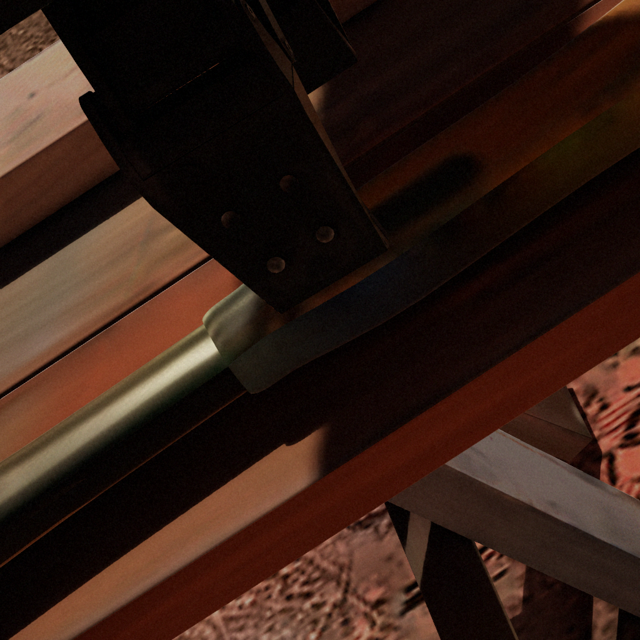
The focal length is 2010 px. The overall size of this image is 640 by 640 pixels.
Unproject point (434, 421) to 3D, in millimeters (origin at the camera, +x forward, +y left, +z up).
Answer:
(490, -28, -25)

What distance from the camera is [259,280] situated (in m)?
0.398

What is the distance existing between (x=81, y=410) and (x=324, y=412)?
0.063 metres

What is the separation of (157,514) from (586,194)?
135mm

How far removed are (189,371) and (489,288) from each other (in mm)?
78

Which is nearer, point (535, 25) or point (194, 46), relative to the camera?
point (194, 46)

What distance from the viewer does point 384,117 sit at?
56.4 cm

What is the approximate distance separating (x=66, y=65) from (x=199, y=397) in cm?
15.6

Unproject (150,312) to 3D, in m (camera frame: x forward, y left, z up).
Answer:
(0.560, 0.047, 0.002)

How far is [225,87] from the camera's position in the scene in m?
0.370

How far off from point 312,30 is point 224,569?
0.440 ft

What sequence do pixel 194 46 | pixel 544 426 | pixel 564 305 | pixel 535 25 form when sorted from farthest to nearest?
pixel 544 426 → pixel 535 25 → pixel 564 305 → pixel 194 46

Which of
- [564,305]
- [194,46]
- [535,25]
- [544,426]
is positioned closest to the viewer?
[194,46]

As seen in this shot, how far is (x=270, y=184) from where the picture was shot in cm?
38.1

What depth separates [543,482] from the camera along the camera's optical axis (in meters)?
1.166

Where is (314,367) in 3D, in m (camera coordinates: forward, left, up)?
(0.515, 0.002, -0.012)

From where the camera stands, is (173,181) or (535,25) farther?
(535,25)

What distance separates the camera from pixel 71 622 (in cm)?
50.0

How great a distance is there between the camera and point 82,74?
1.993ft

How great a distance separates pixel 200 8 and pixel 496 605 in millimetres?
779

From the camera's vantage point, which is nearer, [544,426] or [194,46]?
[194,46]

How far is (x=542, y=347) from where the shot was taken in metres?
0.487

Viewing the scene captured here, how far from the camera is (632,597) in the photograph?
3.943 feet
